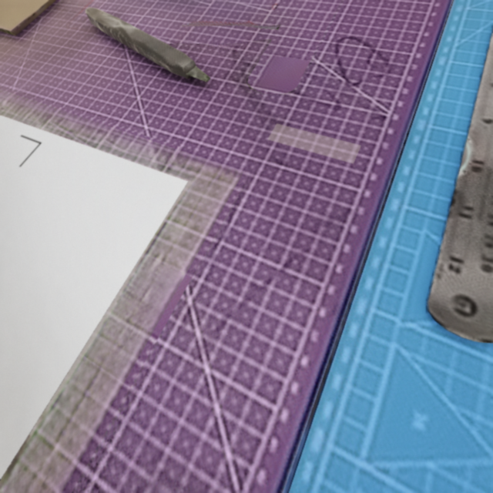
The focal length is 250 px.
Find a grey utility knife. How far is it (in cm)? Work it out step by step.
Position in the image: (170, 62)
Opposite edges: (142, 55), (152, 36)
Apparent size = √((152 − 142)² + (55 − 36)²) = 21 px
Actual size ≈ 1.4 cm
Distance from the camera = focal length × actual size / apparent size = 250 × 1.4 / 21 = 16.7 cm
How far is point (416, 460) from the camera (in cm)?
8.1
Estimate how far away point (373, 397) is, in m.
0.09
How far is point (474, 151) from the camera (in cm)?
11.6
